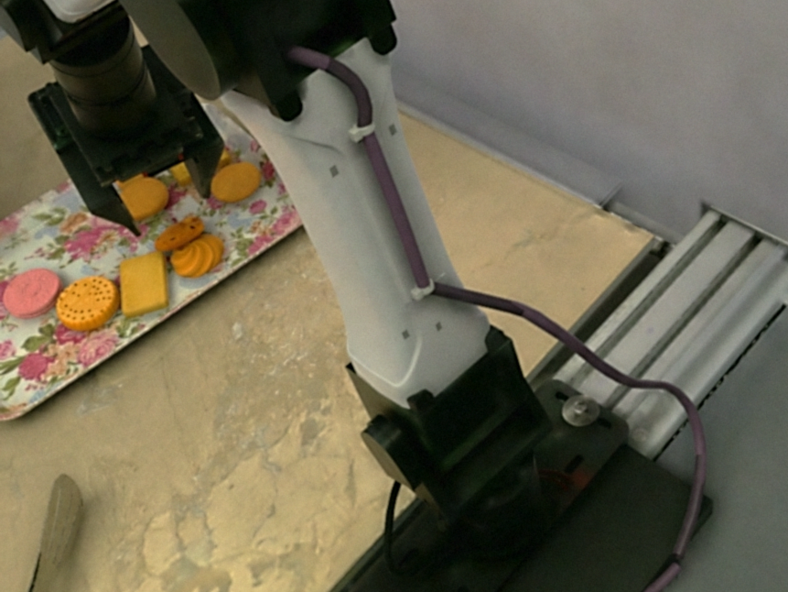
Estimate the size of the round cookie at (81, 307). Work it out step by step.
Actual span ~ 4.8 cm
Edges: (60, 321), (115, 285)
Span in pixels = sqrt((115 - 60)**2 + (321 - 285)**2) = 66 px
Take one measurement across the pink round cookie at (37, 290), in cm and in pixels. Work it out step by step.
Actual span ~ 4.5 cm
Edges: (7, 309), (59, 278)
Span in pixels = sqrt((59 - 7)**2 + (309 - 278)**2) = 61 px
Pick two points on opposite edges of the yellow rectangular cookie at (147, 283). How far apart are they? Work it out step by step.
Actual span ~ 3.8 cm
Edges: (120, 286), (168, 282)
Span in pixels = sqrt((168 - 120)**2 + (286 - 282)**2) = 48 px
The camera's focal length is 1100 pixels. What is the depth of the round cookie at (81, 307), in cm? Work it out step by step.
Depth = focal length * actual span / span in pixels = 1100 * 4.8 / 66 = 80.0 cm
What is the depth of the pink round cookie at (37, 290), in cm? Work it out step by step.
Depth = focal length * actual span / span in pixels = 1100 * 4.5 / 61 = 81.1 cm
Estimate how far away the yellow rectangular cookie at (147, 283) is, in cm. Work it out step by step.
Depth = focal length * actual span / span in pixels = 1100 * 3.8 / 48 = 87.1 cm
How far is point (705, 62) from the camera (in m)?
0.743
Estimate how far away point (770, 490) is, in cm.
68.2
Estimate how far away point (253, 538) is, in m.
0.721
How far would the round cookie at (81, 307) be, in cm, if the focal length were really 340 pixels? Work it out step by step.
Depth = focal length * actual span / span in pixels = 340 * 4.8 / 66 = 24.7 cm
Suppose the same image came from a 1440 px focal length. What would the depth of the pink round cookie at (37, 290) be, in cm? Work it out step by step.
Depth = focal length * actual span / span in pixels = 1440 * 4.5 / 61 = 106.2 cm
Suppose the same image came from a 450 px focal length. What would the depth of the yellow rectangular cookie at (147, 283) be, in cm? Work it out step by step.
Depth = focal length * actual span / span in pixels = 450 * 3.8 / 48 = 35.6 cm
